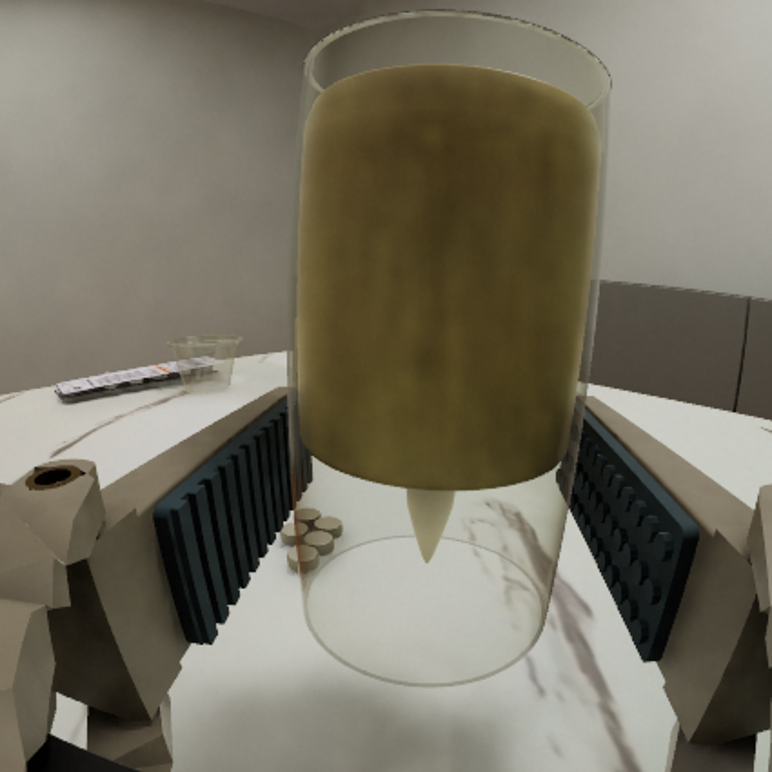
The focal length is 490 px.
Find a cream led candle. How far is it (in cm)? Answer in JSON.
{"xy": [502, 282], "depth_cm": 5.7}
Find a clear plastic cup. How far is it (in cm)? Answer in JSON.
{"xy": [198, 369], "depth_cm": 38.4}
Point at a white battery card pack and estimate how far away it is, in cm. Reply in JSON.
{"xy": [160, 373], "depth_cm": 40.8}
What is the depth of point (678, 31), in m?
1.131
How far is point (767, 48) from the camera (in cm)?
96.3
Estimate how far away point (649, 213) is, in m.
1.364
